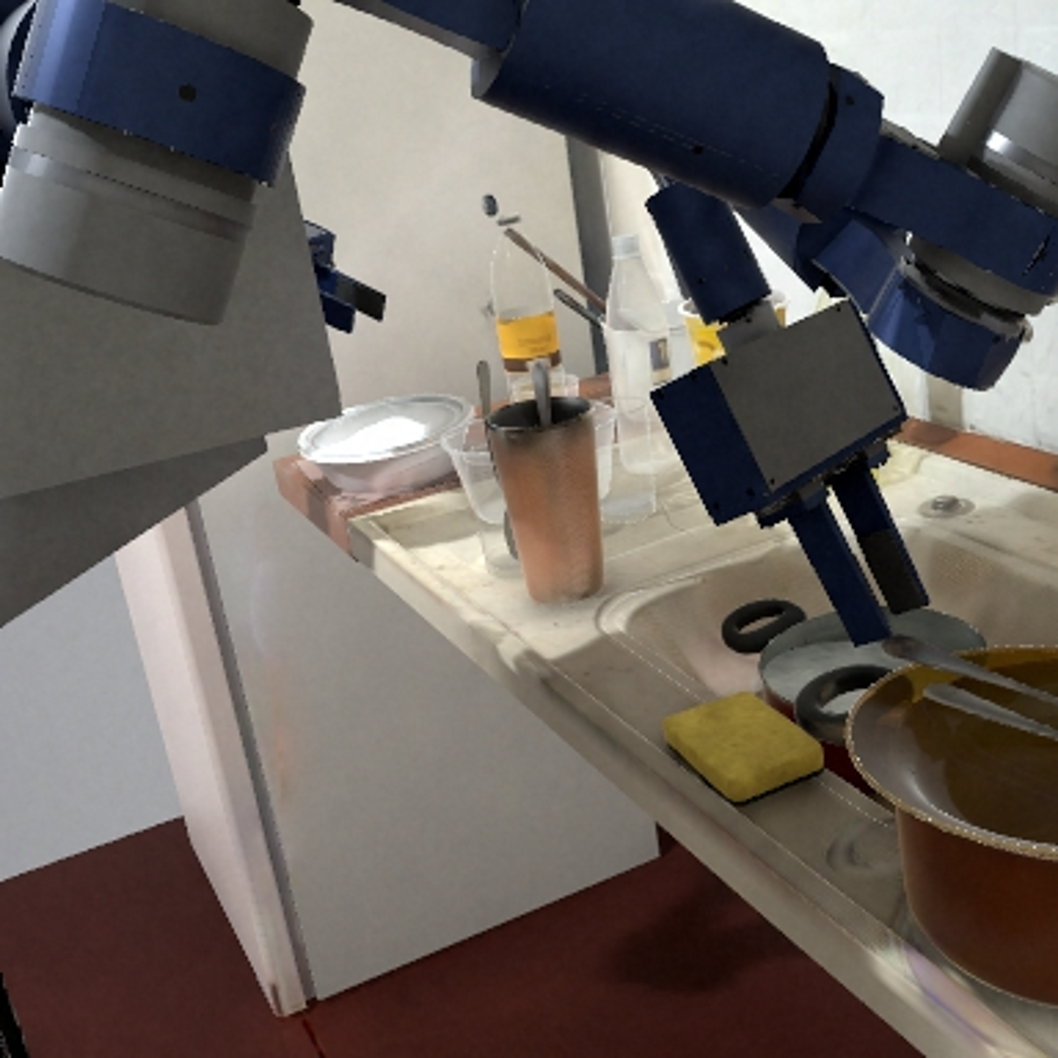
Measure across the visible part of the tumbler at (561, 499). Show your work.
Physical span: about 8.2 cm
Edge pixels: (504, 504), (600, 497)
Span in the image = sqrt((600 - 504)^2 + (504 - 497)^2) = 96 px
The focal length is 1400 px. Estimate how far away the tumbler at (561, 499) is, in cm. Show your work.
Depth = focal length * physical span / span in the image = 1400 * 8.2 / 96 = 119.6 cm
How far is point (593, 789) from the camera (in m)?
2.194
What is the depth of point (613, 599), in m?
1.218
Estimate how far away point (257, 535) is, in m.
1.820
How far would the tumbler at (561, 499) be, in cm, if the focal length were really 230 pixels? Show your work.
Depth = focal length * physical span / span in the image = 230 * 8.2 / 96 = 19.6 cm
